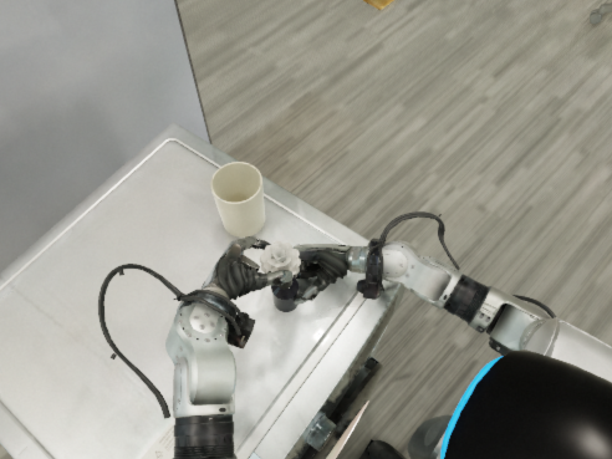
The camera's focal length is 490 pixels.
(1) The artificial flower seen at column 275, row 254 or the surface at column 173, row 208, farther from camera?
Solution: The surface at column 173, row 208
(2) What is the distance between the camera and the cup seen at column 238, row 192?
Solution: 86.3cm
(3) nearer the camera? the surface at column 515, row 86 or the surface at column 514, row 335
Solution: The surface at column 514, row 335
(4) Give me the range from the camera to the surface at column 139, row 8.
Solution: 102.9cm
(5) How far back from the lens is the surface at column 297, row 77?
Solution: 225.1cm
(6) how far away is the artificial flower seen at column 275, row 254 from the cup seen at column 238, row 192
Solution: 24.6cm
